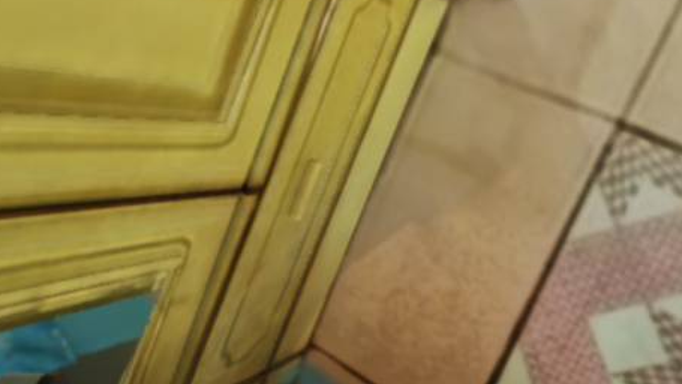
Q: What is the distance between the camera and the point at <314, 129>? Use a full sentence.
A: Measured from the camera, the point at <314, 129> is 836 millimeters away.
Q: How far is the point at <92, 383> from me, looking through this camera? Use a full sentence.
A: Measured from the camera, the point at <92, 383> is 679 millimeters away.
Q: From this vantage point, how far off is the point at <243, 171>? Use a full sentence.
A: The point at <243, 171> sits 746 millimeters from the camera.
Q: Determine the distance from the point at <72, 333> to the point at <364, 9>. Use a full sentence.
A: The 3D distance between the point at <72, 333> and the point at <364, 9> comes to 465 millimeters.
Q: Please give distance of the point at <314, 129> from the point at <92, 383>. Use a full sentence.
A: distance from the point at <314, 129> to the point at <92, 383> is roughly 363 millimeters
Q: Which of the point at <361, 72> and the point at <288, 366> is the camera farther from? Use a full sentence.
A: Of the point at <361, 72> and the point at <288, 366>, the one with the larger depth is the point at <288, 366>.
